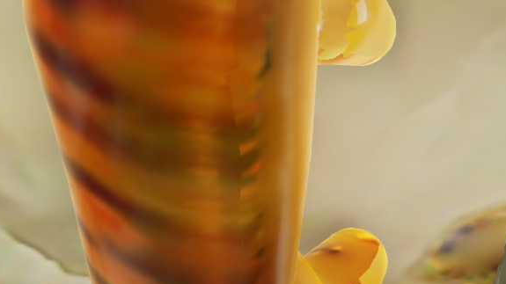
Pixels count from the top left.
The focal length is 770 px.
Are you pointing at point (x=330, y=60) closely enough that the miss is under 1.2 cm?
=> No
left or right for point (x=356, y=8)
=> Right
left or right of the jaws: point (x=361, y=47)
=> Right
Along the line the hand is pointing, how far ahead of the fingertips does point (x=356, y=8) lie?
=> 0.9 cm
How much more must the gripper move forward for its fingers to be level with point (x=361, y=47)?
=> 1.1 cm
